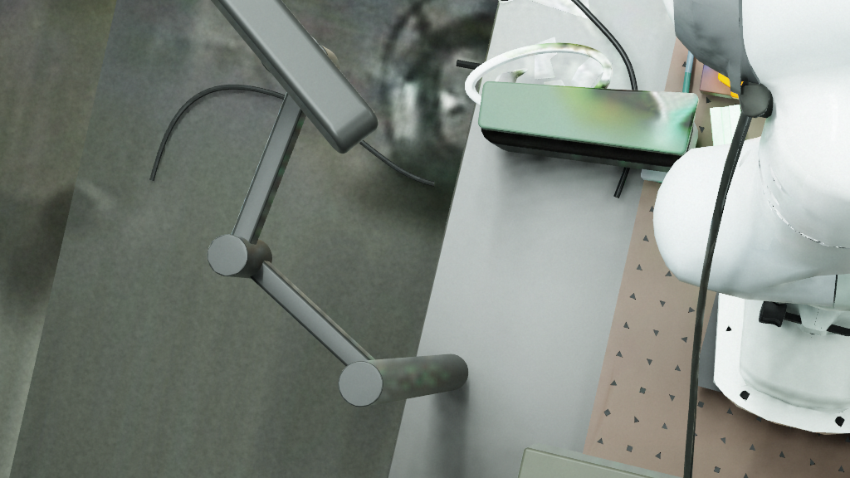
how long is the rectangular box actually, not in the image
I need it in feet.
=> 0.6ft
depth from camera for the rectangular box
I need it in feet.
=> 6.5ft
